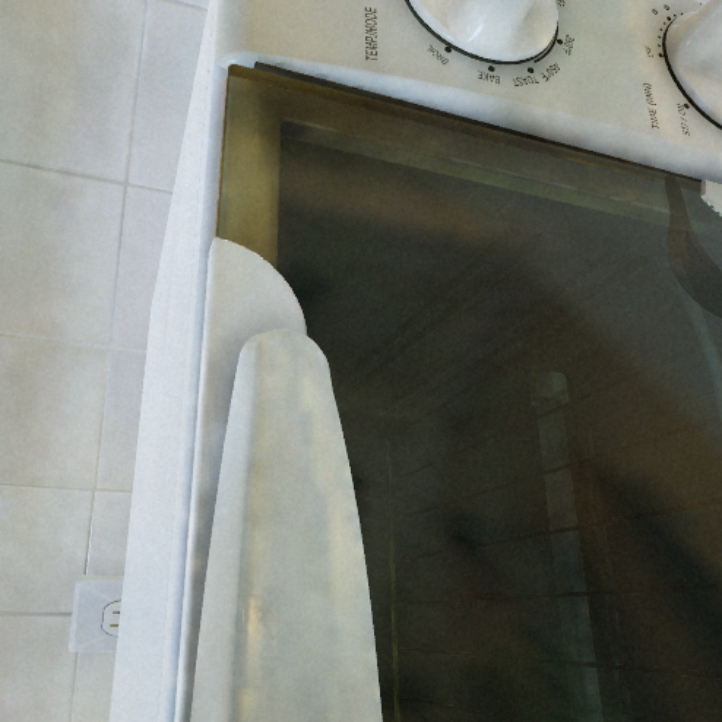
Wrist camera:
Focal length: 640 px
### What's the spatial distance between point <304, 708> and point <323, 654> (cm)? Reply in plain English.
approx 0.6 centimeters

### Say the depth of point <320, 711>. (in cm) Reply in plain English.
6.4 centimeters or so.

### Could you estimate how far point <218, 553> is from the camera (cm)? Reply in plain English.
Point <218, 553> sits about 8.0 centimeters away.

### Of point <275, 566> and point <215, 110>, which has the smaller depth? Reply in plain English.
Point <275, 566> is closer to the camera.

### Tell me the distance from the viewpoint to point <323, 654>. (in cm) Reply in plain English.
Estimated at 6.7 centimeters.

